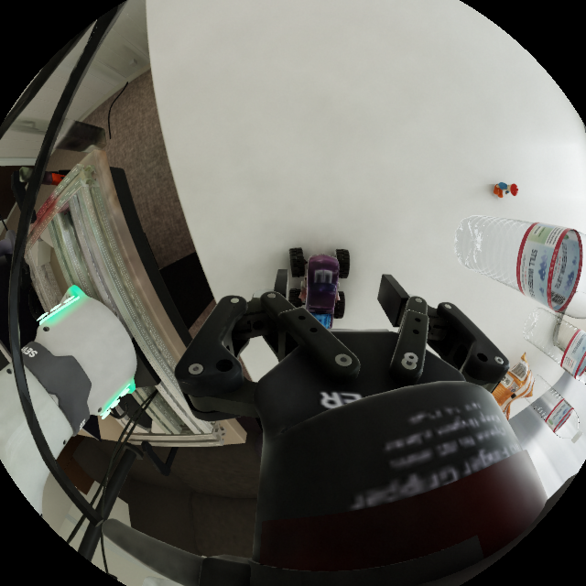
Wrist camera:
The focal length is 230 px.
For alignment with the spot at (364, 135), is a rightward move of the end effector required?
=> Yes.
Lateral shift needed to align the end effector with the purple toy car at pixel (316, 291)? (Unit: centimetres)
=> left: 1.2
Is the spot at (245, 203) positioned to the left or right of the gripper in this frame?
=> left
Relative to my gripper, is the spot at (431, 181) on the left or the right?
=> right
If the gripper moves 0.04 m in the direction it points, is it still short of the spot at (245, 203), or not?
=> Yes.
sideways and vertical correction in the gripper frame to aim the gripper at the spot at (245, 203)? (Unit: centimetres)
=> left: 7.6, then up: 4.8
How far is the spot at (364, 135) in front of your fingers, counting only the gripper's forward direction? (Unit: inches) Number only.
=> 2.9
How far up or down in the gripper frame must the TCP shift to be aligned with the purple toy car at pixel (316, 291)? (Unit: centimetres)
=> down: 1.4
